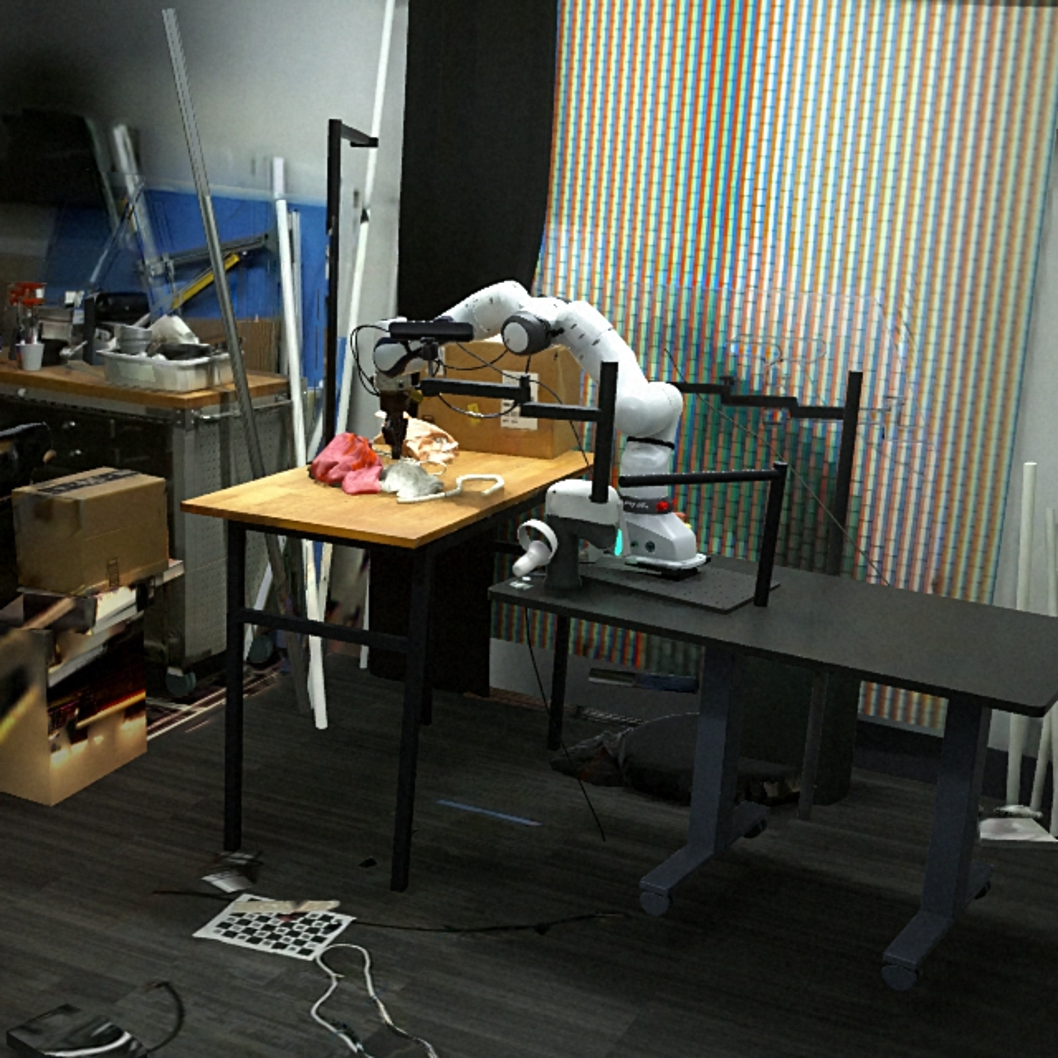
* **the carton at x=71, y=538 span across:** 0.39 m
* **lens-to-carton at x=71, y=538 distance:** 3.83 m
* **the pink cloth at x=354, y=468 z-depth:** 3.75 m
